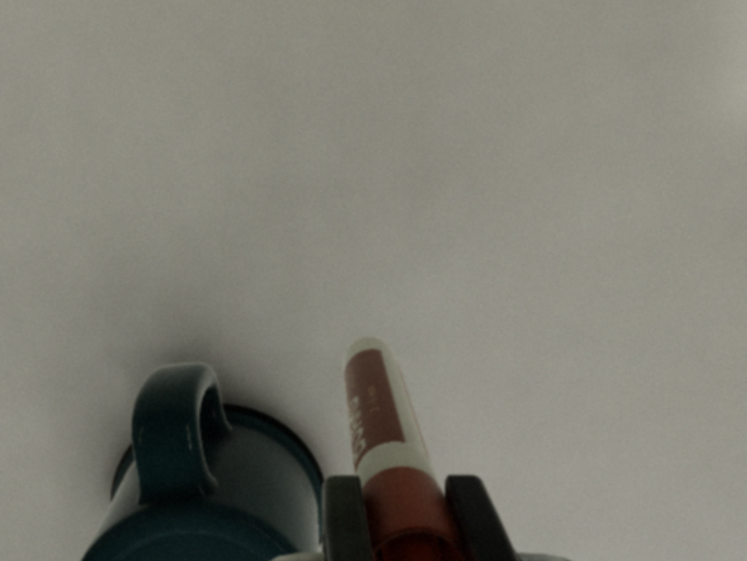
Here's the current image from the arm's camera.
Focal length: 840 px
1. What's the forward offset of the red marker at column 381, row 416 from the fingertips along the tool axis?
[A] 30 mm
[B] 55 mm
A
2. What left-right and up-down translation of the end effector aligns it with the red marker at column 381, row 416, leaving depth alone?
1 mm left, then 10 mm up
